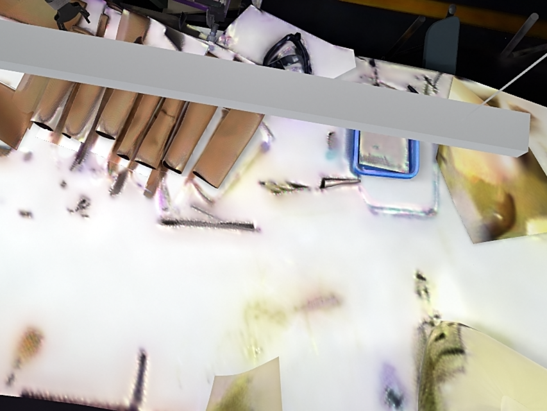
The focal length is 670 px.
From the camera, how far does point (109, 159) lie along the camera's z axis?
2.154 m

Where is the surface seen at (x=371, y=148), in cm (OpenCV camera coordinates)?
(32.2, -18.6, 220.8)

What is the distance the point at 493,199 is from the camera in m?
2.295

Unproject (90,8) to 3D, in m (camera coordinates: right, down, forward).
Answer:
(-0.603, -0.646, 2.199)

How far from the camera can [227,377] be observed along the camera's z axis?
6.806 ft

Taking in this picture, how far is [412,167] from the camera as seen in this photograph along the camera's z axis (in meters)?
2.231

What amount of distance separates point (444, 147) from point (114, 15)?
119.1cm

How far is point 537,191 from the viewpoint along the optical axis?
2.320 metres

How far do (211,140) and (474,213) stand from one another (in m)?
0.917

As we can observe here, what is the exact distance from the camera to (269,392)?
2082mm

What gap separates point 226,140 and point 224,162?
72 millimetres

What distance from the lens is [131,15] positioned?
217.8cm

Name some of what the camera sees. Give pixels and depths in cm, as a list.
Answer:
- brown flattened tube (222, 158): 215.7 cm

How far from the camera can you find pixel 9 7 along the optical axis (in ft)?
7.184

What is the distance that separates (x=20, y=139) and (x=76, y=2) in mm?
464

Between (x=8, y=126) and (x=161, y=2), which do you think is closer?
(x=8, y=126)
